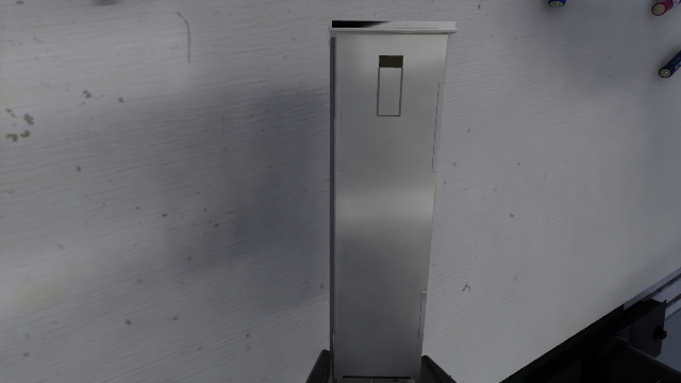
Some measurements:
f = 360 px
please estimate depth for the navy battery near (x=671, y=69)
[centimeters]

~30.4 centimeters

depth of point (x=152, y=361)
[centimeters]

~17.6 centimeters

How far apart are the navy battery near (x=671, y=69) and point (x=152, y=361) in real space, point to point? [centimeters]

~43.4 centimeters

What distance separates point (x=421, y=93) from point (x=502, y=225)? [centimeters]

~21.7 centimeters

